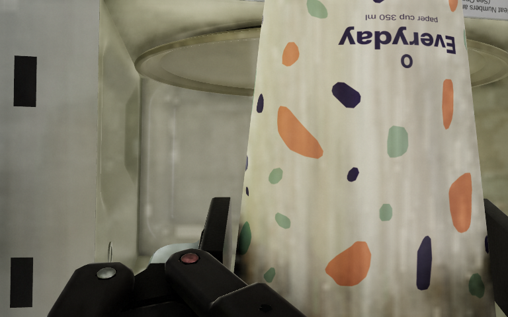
- Measure the sideways offset of the microwave turntable at <211, 64> from the jaws. In centimetres, please. Roughly is fine.
- left: 7 centimeters
- In the gripper's own coordinates, how far up or down is the microwave turntable at <211, 64> from its approach axis (centimetres)? Roughly is fine.
- up: 2 centimeters
- How far must I push the gripper forward so the fingertips line up with the microwave turntable at <211, 64> (centimetres)? Roughly is fine.
- 24 centimeters
